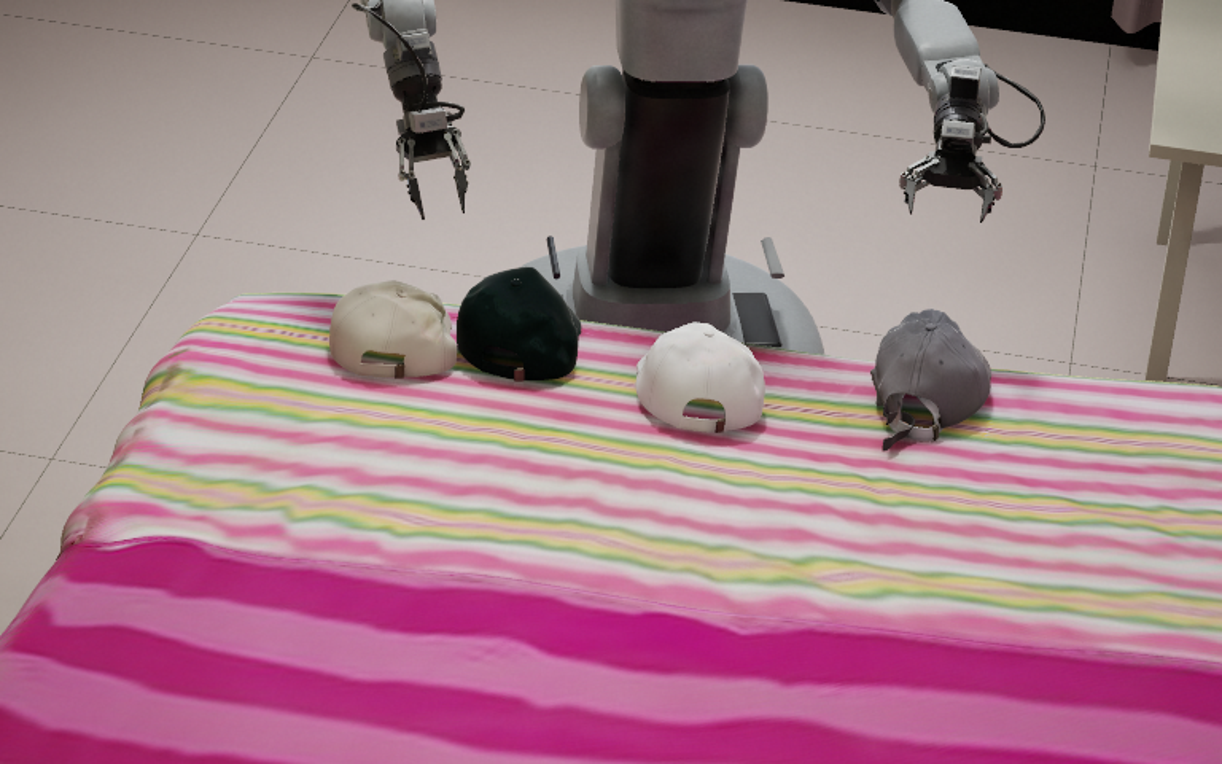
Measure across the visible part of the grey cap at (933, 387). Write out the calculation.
Real span ≈ 16.1 cm
Edges: (887, 332), (961, 421)
Span in the image = √((961 - 887)² + (421 - 332)²) = 116 px
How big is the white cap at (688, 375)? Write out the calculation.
Real span ≈ 18.1 cm
Edges: (638, 372), (764, 382)
Span in the image = √((764 - 638)² + (382 - 372)²) = 126 px
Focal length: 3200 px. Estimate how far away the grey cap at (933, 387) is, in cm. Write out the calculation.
Depth = focal length × real span / span in the image = 3200 × 16.1 / 116 = 444.1 cm
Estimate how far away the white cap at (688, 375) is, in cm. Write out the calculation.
Depth = focal length × real span / span in the image = 3200 × 18.1 / 126 = 459.7 cm
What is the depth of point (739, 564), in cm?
410.1
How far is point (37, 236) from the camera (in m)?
5.810
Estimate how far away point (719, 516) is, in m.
4.190
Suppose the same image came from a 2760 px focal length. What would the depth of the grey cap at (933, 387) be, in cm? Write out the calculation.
Depth = focal length × real span / span in the image = 2760 × 16.1 / 116 = 383.1 cm
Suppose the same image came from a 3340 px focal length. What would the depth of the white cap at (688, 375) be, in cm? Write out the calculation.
Depth = focal length × real span / span in the image = 3340 × 18.1 / 126 = 479.8 cm
